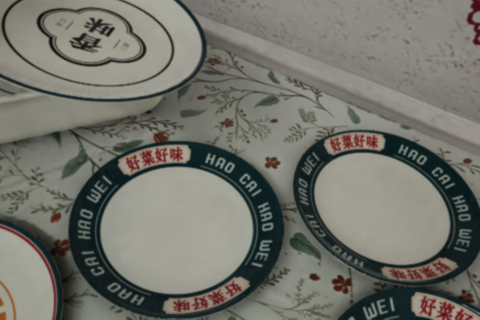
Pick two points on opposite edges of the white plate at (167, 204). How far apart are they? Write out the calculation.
Physical size ≈ 17.8 cm
Edge pixels: (68, 230), (284, 230)
Apparent size = 284 - 68 = 216 px
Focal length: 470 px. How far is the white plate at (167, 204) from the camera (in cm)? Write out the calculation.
Distance from the camera = focal length × physical size / apparent size = 470 × 17.8 / 216 = 38.7 cm
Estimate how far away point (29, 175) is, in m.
0.43
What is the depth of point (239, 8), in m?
0.61
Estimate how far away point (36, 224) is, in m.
0.40
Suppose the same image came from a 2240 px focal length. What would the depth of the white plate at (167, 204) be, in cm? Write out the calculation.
Distance from the camera = focal length × physical size / apparent size = 2240 × 17.8 / 216 = 184.6 cm
